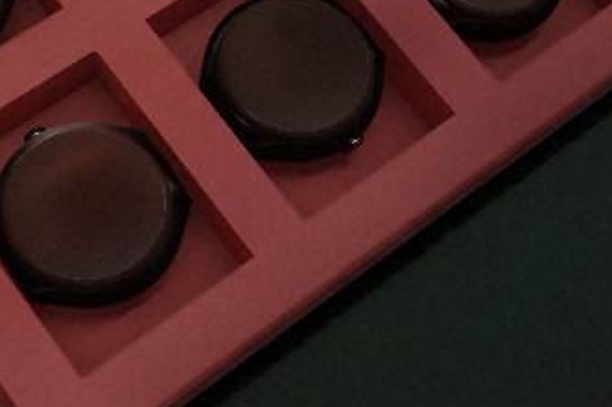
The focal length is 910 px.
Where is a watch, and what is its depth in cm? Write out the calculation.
Position in the image: (294, 61)
Opposite edges: (239, 5), (354, 150)
Size in pixels = √((354 − 239)² + (150 − 5)²) = 185 px
Physical size ≈ 4.9 cm
Depth = focal length × physical size ÷ size in pixels = 910 × 4.9 ÷ 185 = 24.1 cm
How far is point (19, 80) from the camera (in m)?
0.225
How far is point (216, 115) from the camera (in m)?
0.228
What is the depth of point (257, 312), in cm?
21.5
